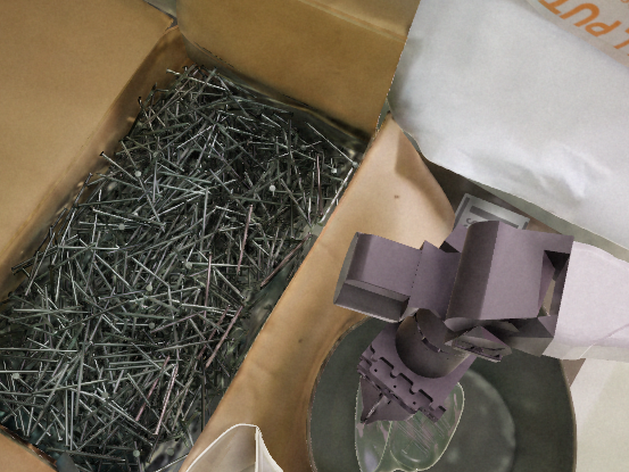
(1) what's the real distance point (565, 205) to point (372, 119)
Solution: 214 mm
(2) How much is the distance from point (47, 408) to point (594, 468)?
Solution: 598 mm
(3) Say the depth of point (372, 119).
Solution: 713 mm
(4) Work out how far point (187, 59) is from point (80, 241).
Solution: 240 mm
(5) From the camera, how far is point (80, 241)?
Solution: 750 mm
